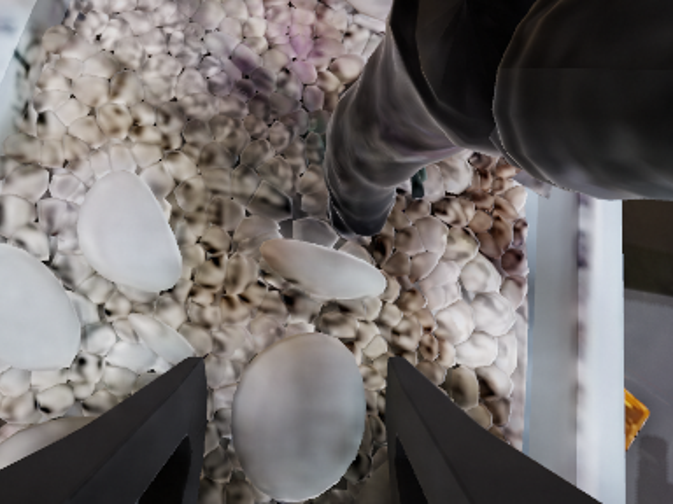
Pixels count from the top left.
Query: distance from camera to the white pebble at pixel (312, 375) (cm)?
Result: Approximately 9.9cm
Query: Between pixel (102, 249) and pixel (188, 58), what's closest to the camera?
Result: Pixel (102, 249)
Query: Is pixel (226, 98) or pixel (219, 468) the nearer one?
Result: Pixel (219, 468)
